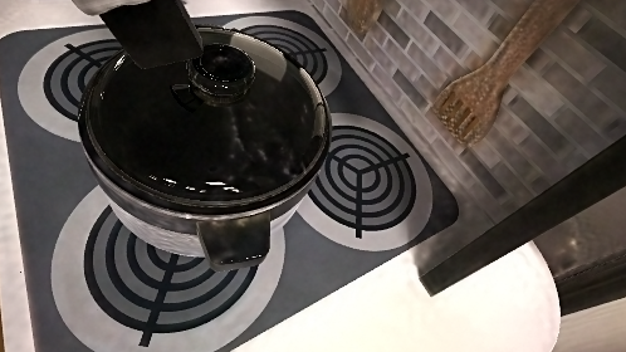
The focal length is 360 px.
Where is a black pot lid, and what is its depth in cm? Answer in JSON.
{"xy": [269, 138], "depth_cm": 16.3}
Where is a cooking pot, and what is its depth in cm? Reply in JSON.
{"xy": [221, 239], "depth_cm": 14.9}
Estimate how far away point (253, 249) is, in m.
0.150
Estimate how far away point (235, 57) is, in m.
0.170
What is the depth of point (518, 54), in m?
0.213
